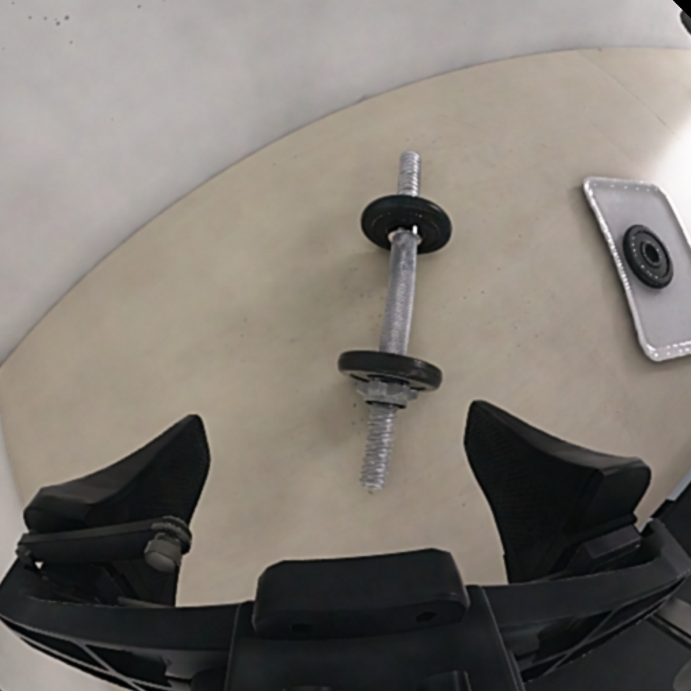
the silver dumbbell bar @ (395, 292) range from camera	12 inches.
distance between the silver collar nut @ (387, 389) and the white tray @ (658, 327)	15 inches.
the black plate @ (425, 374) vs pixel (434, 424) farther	Pixel (434, 424).
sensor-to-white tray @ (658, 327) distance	13 inches.
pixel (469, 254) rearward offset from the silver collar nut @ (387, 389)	4 inches.
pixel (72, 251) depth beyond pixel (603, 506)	13 inches.
